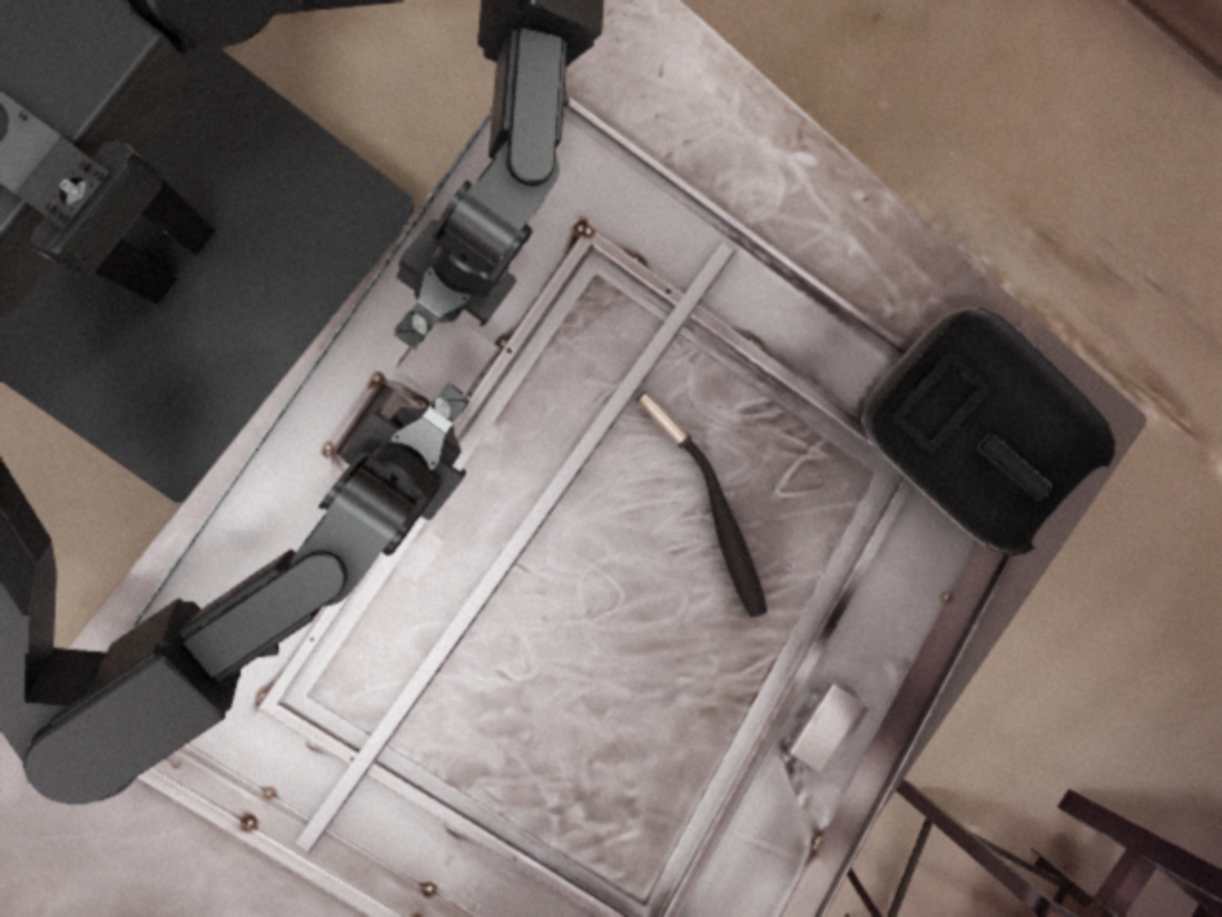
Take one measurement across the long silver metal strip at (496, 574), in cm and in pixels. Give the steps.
True span ≈ 85.6 cm
Opposite edges: (302, 847), (729, 247)
Span in the image = √((729 - 302)² + (847 - 247)²) = 736 px
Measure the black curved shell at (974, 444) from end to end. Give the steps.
True span ≈ 21.3 cm
Opposite edges: (926, 496), (1050, 363)
Span in the image = √((1050 - 926)² + (496 - 363)²) = 182 px
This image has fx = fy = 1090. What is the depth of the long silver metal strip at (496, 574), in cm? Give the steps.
Depth = focal length · true span / span in the image = 1090 · 85.6 / 736 = 126.8 cm
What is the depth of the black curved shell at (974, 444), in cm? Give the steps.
Depth = focal length · true span / span in the image = 1090 · 21.3 / 182 = 127.6 cm
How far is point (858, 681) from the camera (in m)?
1.365
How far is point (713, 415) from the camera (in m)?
1.334
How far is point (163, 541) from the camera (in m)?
1.232
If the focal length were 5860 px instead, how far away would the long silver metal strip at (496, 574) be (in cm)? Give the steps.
Depth = focal length · true span / span in the image = 5860 · 85.6 / 736 = 681.5 cm
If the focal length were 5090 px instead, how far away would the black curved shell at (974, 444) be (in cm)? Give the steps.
Depth = focal length · true span / span in the image = 5090 · 21.3 / 182 = 595.7 cm
